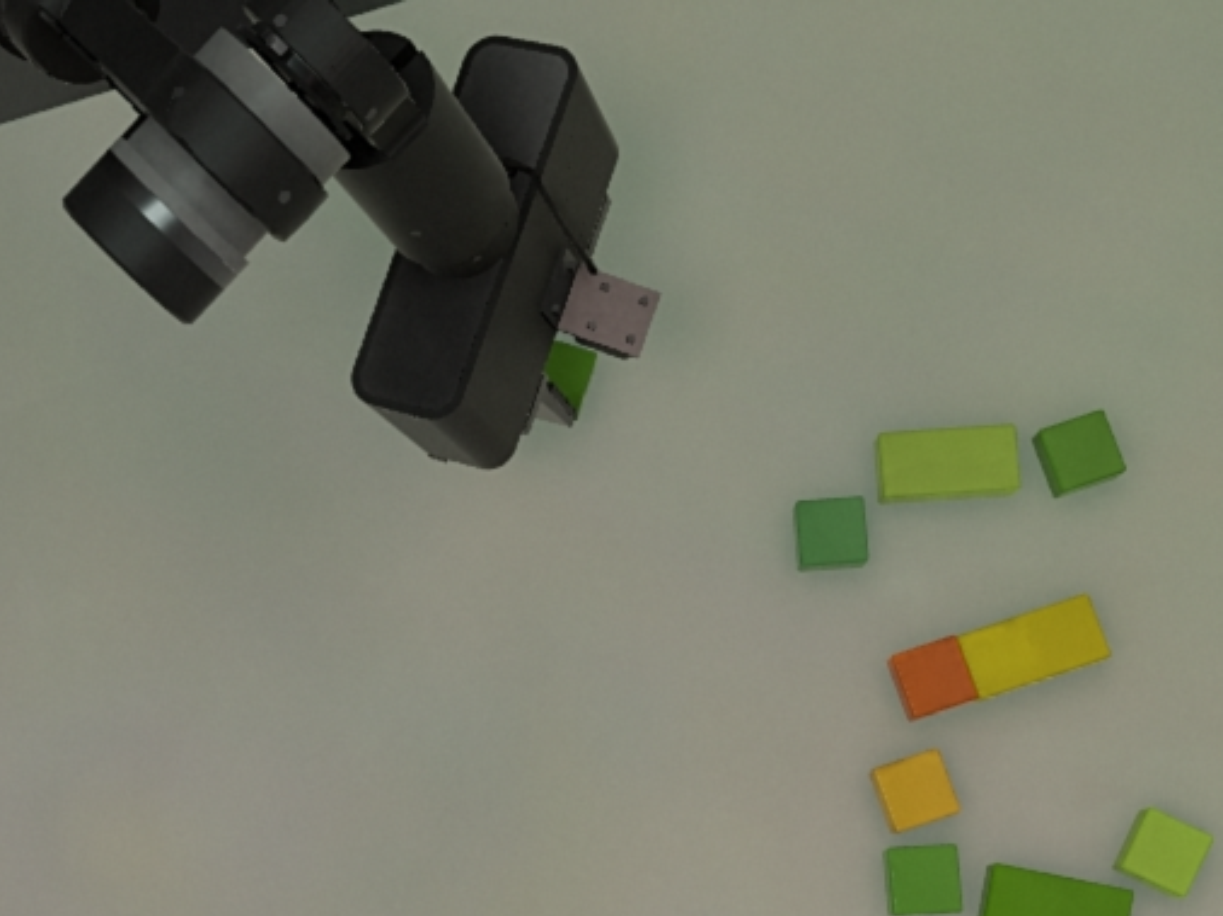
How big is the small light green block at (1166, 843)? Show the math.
True size ≈ 3.1 cm
Edges: (1145, 886), (1179, 819)
Size in pixels = √((1179 − 1145)² + (886 − 819)²) = 75 px
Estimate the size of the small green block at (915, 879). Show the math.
True size ≈ 3.0 cm
Edges: (884, 882), (958, 877)
Size in pixels = √((958 − 884)² + (882 − 877)²) = 74 px
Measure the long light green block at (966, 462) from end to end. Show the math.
True size ≈ 5.9 cm
Edges: (875, 469), (1016, 459)
Size in pixels = √((1016 − 875)² + (469 − 459)²) = 141 px
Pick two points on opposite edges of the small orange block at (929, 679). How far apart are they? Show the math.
True size ≈ 3.0 cm
Edges: (897, 690), (966, 667)
Size in pixels = √((966 − 897)² + (690 − 667)²) = 73 px
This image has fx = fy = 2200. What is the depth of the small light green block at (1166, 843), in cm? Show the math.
Depth = focal length × true size ÷ size in pixels = 2200 × 3.1 ÷ 75 = 90.9 cm
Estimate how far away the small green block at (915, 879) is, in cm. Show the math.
Depth = focal length × true size ÷ size in pixels = 2200 × 3.0 ÷ 74 = 89.2 cm
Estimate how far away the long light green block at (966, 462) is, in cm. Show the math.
Depth = focal length × true size ÷ size in pixels = 2200 × 5.9 ÷ 141 = 92.1 cm
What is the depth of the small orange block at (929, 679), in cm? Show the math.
Depth = focal length × true size ÷ size in pixels = 2200 × 3.0 ÷ 73 = 90.4 cm
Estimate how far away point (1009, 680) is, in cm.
92.8
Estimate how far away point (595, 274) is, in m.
0.856
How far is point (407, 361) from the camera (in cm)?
81.0
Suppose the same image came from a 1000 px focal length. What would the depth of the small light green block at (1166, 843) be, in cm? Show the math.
Depth = focal length × true size ÷ size in pixels = 1000 × 3.1 ÷ 75 = 41.3 cm
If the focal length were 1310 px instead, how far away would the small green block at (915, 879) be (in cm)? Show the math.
Depth = focal length × true size ÷ size in pixels = 1310 × 3.0 ÷ 74 = 53.1 cm
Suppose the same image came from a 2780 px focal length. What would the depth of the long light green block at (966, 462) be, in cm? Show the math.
Depth = focal length × true size ÷ size in pixels = 2780 × 5.9 ÷ 141 = 116.3 cm
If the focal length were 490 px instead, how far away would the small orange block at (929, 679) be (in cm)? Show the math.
Depth = focal length × true size ÷ size in pixels = 490 × 3.0 ÷ 73 = 20.1 cm
